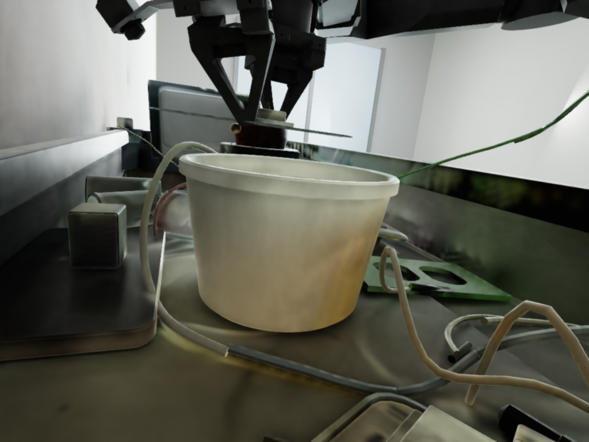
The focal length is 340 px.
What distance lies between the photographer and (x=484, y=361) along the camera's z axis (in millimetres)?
126

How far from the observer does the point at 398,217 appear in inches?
15.33

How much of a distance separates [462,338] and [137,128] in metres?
1.433

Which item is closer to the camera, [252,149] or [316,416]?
[316,416]

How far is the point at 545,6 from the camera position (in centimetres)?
55.4

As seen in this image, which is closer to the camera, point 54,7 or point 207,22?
point 207,22

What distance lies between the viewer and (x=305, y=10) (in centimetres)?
38.6

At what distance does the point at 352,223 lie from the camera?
155 millimetres

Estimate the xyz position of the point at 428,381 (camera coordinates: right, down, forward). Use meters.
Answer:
(0.052, 0.062, 0.133)

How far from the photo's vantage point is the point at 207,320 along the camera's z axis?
0.174m

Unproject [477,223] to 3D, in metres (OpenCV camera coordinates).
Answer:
(0.155, 0.002, 0.291)

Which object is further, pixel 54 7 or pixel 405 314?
pixel 54 7

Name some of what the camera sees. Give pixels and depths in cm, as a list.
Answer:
- cords (420, 388): 13.2 cm
- small block (104, 225): 18.8 cm
- white plastic tub (251, 209): 14.5 cm
- flat green plate (475, 288): 24.8 cm

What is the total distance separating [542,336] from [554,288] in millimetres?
136

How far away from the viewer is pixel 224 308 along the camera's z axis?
17.1 cm

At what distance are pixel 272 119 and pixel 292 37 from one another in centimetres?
10.0

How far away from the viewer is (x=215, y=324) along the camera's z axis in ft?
0.563

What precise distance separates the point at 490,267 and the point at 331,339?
0.589 ft
